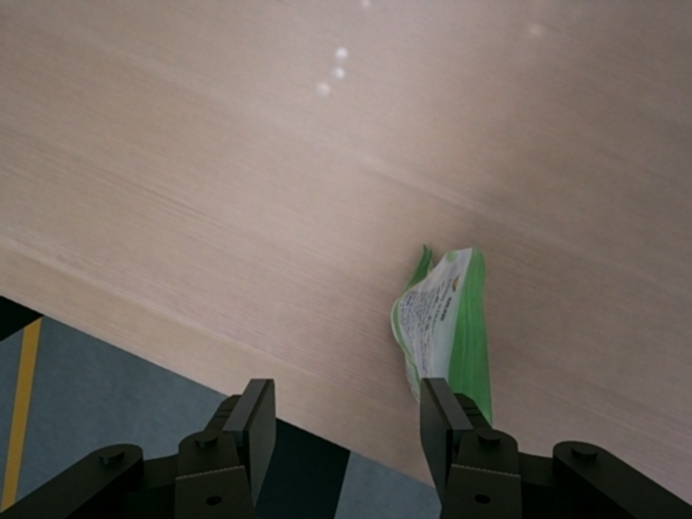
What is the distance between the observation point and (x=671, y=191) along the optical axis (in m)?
0.310

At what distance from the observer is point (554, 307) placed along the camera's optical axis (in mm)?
351

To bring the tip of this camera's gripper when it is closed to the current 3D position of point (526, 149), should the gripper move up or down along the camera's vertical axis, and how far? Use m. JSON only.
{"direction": "up", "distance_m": 0.119}

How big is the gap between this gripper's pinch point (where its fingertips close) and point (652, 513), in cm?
8.4

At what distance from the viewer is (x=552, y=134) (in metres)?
0.311

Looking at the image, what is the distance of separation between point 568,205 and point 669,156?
0.065 meters

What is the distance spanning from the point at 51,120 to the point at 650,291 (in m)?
0.455

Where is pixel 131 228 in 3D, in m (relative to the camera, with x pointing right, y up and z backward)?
(-0.173, 0.025, -0.392)

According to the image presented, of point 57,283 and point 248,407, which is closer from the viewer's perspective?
point 248,407

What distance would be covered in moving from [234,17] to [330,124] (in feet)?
0.305

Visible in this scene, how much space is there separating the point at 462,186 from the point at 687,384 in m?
0.220

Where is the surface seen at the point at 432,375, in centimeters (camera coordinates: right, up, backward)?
(4.3, -5.8, -24.3)

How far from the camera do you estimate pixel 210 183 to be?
1.201 ft

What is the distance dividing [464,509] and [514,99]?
285 millimetres

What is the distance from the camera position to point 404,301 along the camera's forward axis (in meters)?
0.314

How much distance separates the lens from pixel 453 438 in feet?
0.379

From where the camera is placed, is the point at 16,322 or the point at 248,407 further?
the point at 16,322

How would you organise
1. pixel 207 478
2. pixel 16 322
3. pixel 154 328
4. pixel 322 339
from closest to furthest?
1. pixel 207 478
2. pixel 322 339
3. pixel 154 328
4. pixel 16 322

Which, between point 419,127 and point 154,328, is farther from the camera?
point 154,328

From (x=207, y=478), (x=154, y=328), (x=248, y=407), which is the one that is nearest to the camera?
(x=207, y=478)

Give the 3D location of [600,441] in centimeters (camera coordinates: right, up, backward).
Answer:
(20.0, -14.4, -38.2)

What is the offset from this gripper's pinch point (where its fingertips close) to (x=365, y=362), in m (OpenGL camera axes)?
(0.015, -0.037, -0.247)

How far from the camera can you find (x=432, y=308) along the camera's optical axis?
0.862ft

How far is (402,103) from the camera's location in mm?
321

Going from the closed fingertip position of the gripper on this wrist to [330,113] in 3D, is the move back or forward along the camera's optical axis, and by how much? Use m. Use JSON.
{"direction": "forward", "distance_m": 0.183}

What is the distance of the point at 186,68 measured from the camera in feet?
1.113

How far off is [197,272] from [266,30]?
19.1 cm
